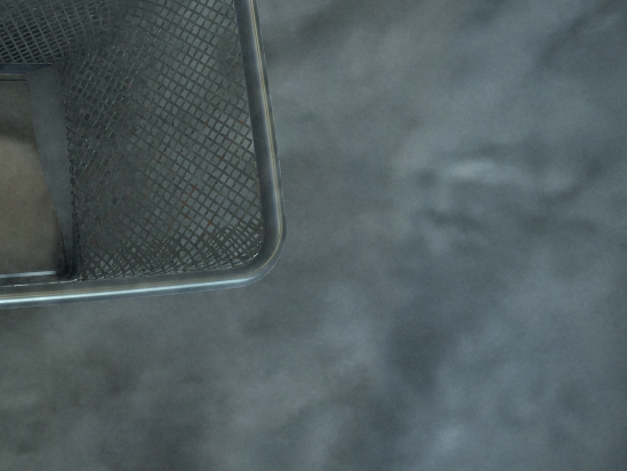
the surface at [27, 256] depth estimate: 0.427 metres.
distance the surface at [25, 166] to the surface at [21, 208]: 0.013 metres.
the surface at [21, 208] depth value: 0.429 metres.
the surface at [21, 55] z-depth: 0.426 metres.
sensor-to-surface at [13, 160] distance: 0.430 metres.
